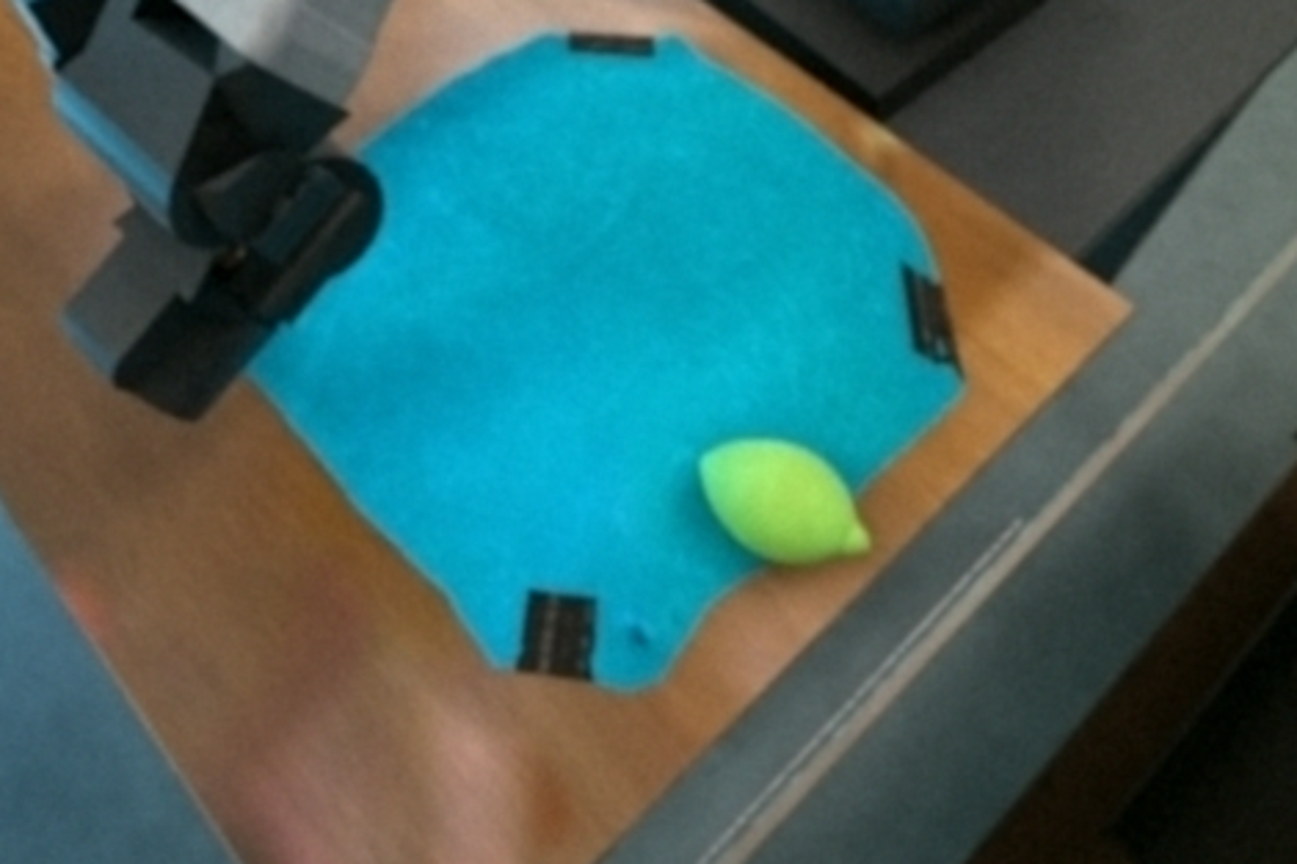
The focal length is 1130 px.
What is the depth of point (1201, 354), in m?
0.421
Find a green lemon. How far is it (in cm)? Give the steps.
Pixel: (801, 520)
Opposite edges: (709, 502), (849, 502)
Size in pixels = 849 - 709 = 140 px
Actual size: about 5.7 cm
Depth = focal length * actual size / size in pixels = 1130 * 5.7 / 140 = 46.0 cm
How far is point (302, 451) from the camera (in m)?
0.531
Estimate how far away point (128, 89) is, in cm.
36.1
